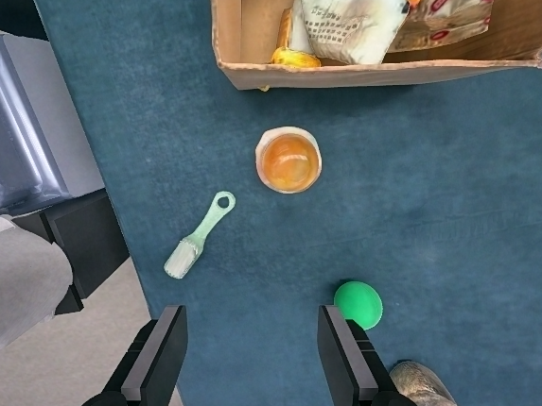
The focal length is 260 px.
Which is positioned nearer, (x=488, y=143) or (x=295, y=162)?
(x=295, y=162)

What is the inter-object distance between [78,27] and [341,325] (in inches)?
16.86

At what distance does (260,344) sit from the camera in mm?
448

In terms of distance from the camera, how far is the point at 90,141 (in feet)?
1.122

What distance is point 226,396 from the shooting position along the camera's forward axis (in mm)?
481

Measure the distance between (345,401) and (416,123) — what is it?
35.4 cm

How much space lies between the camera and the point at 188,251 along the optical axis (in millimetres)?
377

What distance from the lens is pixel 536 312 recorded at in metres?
0.435

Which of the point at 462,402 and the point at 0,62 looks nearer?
the point at 0,62

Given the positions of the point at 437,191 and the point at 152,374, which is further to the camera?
the point at 437,191

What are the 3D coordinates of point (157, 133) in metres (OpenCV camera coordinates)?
(-0.157, -0.096, 0.341)

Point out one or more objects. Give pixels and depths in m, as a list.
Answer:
- white packet [375,15]: 0.224 m
- light green brush [181,264]: 0.383 m
- orange jelly cup [288,169]: 0.305 m

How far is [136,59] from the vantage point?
12.32 inches

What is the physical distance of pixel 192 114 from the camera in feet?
1.099

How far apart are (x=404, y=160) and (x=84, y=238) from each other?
1.710 ft

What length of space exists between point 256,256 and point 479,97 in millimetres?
363

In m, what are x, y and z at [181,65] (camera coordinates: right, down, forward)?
(-0.117, -0.178, 0.316)

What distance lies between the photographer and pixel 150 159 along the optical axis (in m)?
0.351
